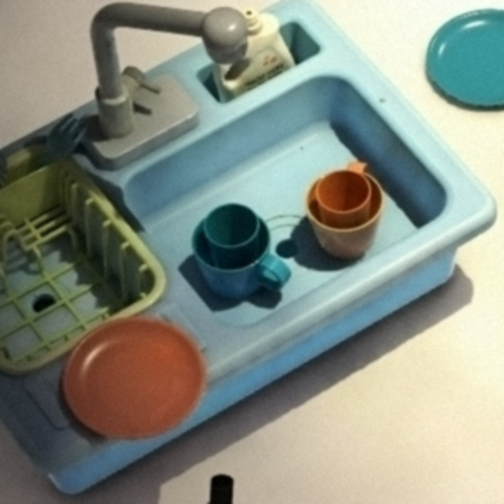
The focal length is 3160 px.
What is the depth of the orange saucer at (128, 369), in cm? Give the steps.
True span ≈ 10.0 cm
Opposite edges: (62, 378), (205, 378)
Apparent span = 205 - 62 = 143 px
Depth = focal length × true span / apparent span = 3160 × 10.0 / 143 = 221.0 cm
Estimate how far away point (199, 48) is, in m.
2.41
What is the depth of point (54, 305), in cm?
233.0
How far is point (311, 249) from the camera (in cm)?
236.2
